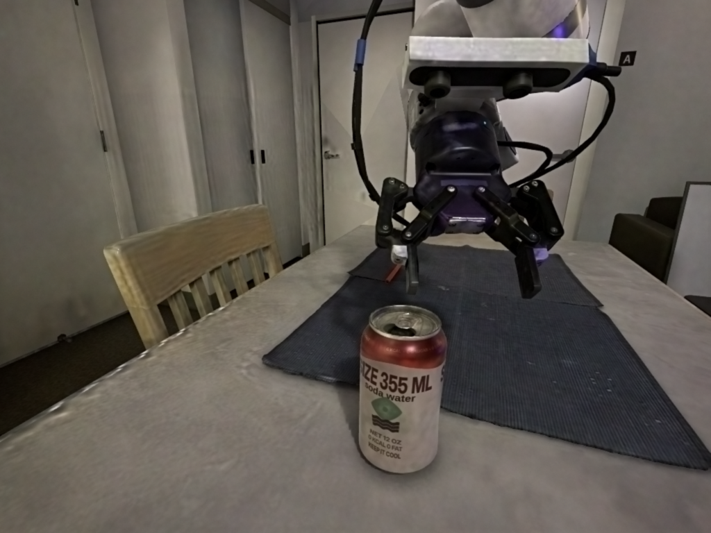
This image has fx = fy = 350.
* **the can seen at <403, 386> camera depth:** 245 mm.
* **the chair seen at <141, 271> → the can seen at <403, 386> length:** 423 mm.
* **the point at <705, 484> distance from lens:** 271 mm.
